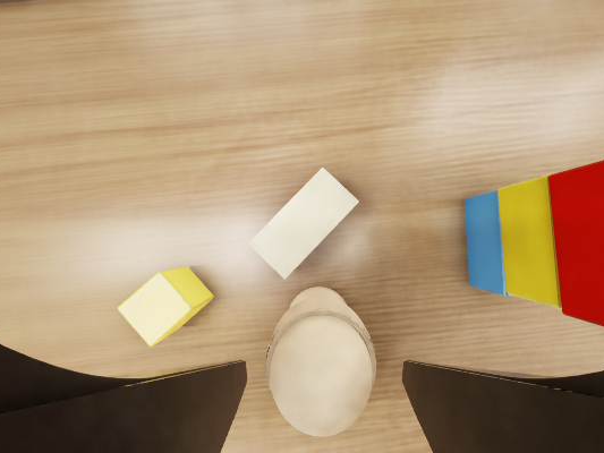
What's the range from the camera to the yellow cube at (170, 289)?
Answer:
Around 127 millimeters.
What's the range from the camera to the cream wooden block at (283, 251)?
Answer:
Around 123 millimeters.
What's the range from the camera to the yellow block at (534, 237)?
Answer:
Around 94 millimeters.
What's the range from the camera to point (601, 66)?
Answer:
Around 145 millimeters.
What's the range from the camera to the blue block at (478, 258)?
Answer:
Around 132 millimeters.
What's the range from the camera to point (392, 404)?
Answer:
Around 140 millimeters.
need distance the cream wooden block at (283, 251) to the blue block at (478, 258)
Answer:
It comes to 125 millimeters.
